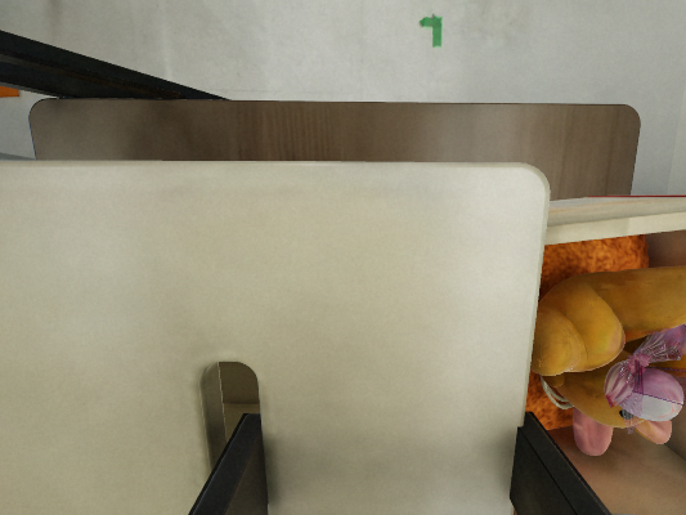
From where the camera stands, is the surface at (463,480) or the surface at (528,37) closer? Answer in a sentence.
The nearer one is the surface at (463,480).
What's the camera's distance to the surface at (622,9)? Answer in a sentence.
It's 0.805 meters away.
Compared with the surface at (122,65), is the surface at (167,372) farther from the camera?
no
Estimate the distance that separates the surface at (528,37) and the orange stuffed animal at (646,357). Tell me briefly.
Close to 1.072 meters.
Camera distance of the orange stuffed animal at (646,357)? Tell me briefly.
0.088 meters.
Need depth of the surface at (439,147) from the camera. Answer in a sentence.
That's 0.229 meters.
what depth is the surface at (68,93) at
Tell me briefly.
0.235 meters or so.
